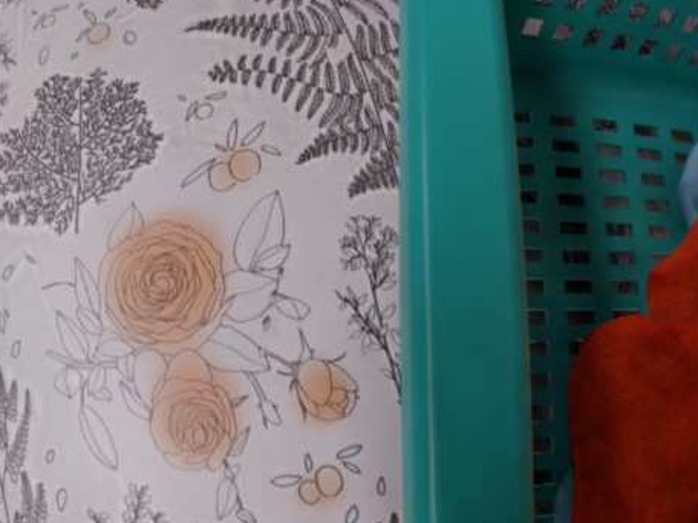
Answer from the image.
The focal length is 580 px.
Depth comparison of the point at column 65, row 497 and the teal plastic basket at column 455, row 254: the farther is the point at column 65, row 497.
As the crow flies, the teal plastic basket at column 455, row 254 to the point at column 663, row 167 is sixteen centimetres.
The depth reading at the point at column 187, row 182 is eighteen centimetres.
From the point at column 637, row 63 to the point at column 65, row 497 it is twenty-three centimetres.
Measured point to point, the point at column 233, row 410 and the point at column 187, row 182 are seven centimetres apart.
